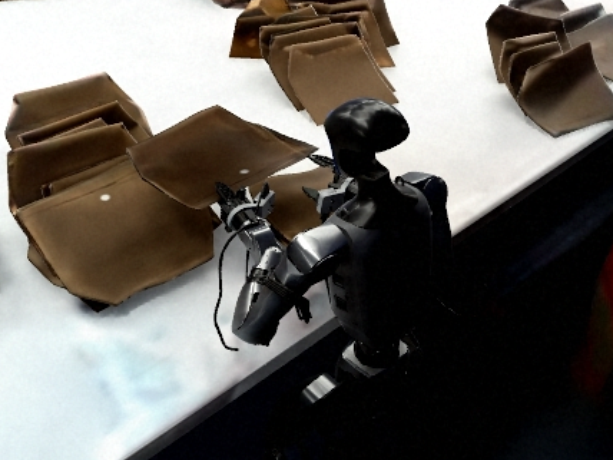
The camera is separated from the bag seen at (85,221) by 1.45 m.
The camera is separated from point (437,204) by 1.28 m.
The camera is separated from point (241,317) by 1.21 m.
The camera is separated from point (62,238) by 1.41 m.
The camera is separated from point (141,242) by 1.48 m.
